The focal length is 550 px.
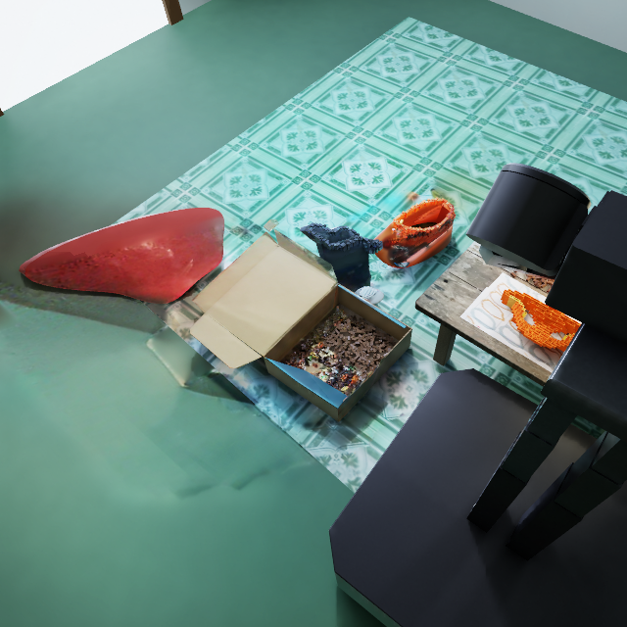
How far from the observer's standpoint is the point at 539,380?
130.7cm

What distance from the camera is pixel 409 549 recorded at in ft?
3.932

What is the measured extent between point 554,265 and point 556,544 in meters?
0.781

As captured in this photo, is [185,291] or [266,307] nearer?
[266,307]

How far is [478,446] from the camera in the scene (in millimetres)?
1314

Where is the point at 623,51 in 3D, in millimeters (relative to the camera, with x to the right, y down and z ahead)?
(1418, -1199, 2528)

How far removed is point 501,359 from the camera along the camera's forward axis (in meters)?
1.353

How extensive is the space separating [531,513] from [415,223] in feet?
3.913

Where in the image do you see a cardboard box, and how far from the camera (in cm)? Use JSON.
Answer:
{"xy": [295, 304], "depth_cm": 174.6}

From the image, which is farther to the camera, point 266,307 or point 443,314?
point 266,307

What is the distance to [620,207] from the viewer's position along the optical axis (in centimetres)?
65.2

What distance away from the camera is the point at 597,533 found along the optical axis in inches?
46.80

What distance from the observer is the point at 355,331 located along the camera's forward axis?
1.776m

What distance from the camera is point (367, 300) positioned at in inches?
70.26

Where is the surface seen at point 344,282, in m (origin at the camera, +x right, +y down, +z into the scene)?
(0.104, -0.104, 1.871)

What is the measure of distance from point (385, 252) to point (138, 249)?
0.870 meters

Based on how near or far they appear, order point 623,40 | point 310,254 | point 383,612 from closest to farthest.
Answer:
1. point 383,612
2. point 310,254
3. point 623,40

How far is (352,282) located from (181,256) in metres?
0.604
